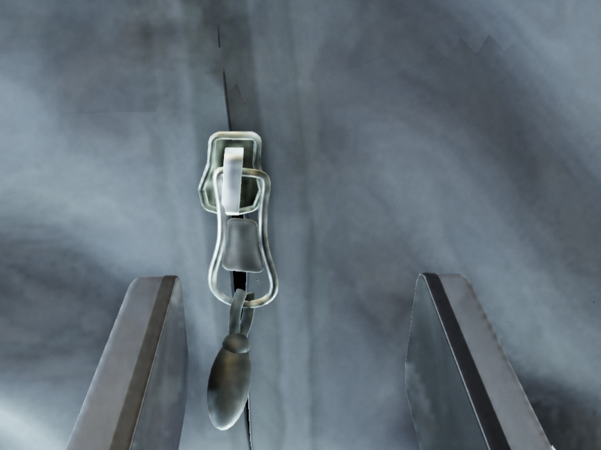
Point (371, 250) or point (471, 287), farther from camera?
point (371, 250)
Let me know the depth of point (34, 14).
77 mm
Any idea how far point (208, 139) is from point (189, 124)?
4 mm
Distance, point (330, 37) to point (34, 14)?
42 mm
